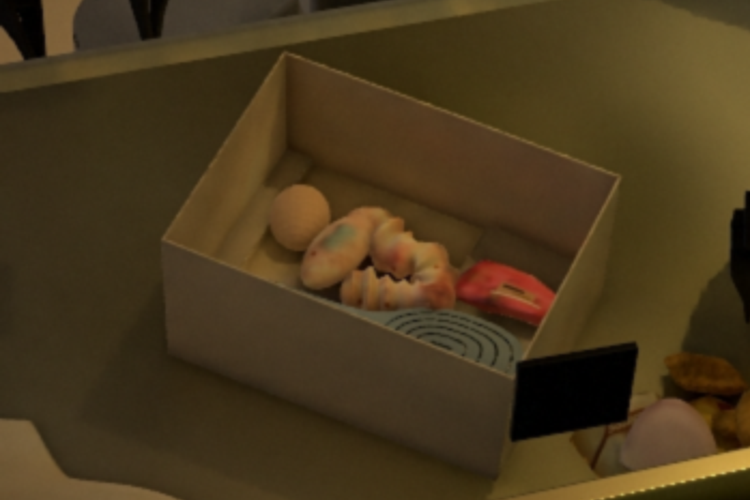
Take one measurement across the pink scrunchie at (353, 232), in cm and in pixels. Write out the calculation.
True size ≈ 12.2 cm
Edge pixels: (318, 234), (455, 302)
Apparent size = √((455 − 318)² + (302 − 234)²) = 153 px
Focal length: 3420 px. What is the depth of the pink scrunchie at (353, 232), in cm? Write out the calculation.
Depth = focal length × true size / apparent size = 3420 × 12.2 / 153 = 272.7 cm
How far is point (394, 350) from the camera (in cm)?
256.1
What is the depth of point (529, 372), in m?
2.349
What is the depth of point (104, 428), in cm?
264.1
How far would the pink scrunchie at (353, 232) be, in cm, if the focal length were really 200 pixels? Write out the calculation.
Depth = focal length × true size / apparent size = 200 × 12.2 / 153 = 15.9 cm
